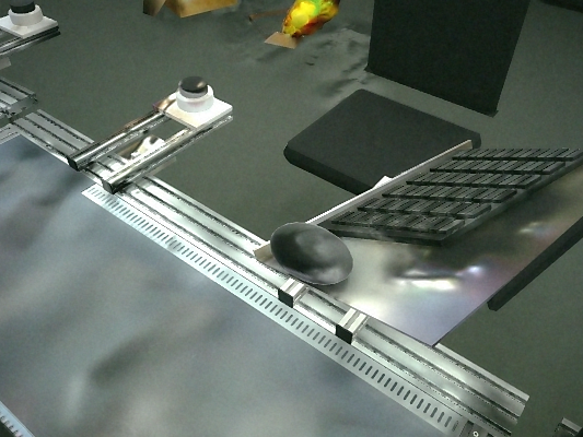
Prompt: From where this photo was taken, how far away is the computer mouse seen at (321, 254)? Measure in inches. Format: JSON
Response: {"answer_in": 17.8}

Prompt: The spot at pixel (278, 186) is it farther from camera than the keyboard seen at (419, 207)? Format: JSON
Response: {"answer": true}

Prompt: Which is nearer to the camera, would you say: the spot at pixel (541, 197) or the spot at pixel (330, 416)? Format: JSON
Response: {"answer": "spot at pixel (541, 197)"}

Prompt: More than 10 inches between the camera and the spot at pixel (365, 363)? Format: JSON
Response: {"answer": true}

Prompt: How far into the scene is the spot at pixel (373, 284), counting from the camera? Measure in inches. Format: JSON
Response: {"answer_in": 17.8}

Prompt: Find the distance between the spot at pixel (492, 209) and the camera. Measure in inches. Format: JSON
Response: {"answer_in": 18.9}

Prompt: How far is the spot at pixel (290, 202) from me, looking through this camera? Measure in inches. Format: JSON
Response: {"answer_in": 86.6}

